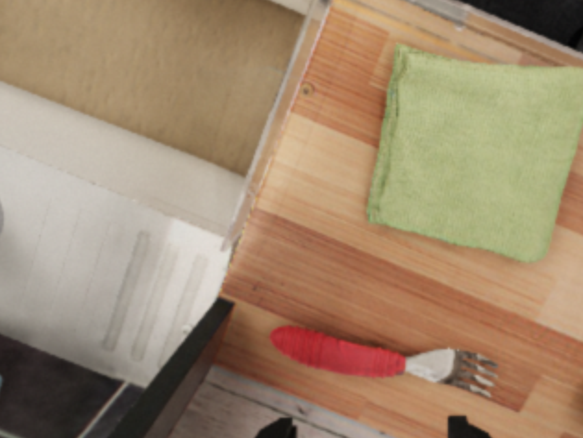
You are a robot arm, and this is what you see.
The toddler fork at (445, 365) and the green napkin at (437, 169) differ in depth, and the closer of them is the green napkin.
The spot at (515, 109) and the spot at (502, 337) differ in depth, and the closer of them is the spot at (515, 109).
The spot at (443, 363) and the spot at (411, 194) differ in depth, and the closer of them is the spot at (411, 194).
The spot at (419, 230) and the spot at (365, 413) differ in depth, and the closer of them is the spot at (419, 230).
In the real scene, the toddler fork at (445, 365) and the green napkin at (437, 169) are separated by 0.123 m, point to point.
